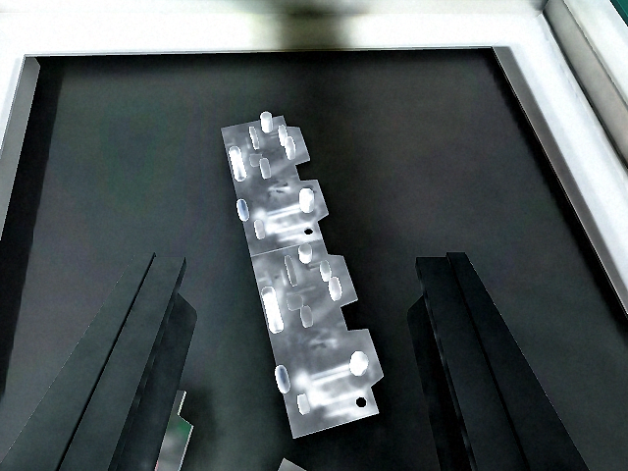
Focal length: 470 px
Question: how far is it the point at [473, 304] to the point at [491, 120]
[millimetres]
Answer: 177

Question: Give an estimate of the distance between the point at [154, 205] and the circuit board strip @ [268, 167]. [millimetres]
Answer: 57

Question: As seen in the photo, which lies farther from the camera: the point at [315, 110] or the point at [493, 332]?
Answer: point at [315, 110]

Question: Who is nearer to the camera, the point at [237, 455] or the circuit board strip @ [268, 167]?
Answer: point at [237, 455]

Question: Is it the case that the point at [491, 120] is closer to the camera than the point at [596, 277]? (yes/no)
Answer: no

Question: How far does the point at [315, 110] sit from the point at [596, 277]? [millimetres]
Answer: 157

